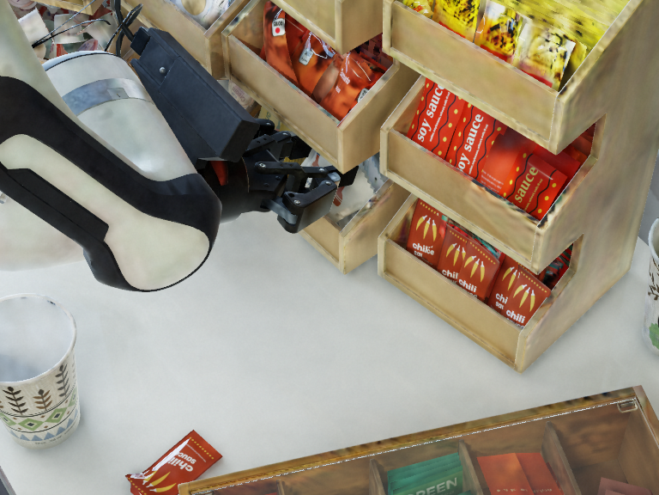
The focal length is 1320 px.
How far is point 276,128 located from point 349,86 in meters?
0.13

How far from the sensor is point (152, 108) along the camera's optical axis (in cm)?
92.4

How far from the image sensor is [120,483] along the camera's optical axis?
1059 millimetres

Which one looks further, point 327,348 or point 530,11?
point 327,348

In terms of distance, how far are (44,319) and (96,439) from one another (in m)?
0.11

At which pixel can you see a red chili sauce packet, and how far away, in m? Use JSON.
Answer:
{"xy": [478, 265], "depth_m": 1.117}

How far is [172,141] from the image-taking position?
2.993 ft

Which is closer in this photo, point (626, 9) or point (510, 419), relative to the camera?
point (626, 9)

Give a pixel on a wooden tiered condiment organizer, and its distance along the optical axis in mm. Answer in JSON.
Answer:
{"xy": [587, 209], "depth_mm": 1031}

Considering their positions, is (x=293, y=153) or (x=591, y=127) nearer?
(x=591, y=127)

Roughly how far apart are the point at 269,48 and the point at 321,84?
5.4 cm

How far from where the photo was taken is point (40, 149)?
2.511ft

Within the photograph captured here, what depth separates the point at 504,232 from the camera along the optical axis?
1.03m

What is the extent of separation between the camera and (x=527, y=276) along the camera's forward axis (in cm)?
109.9

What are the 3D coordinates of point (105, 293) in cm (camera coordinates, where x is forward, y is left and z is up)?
(119.0, 20.2, -4.1)

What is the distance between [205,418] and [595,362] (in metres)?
0.34

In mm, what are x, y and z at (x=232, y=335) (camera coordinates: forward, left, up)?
(1156, 85, -77)

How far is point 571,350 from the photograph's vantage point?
114.0 centimetres

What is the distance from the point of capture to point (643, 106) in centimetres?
100.6
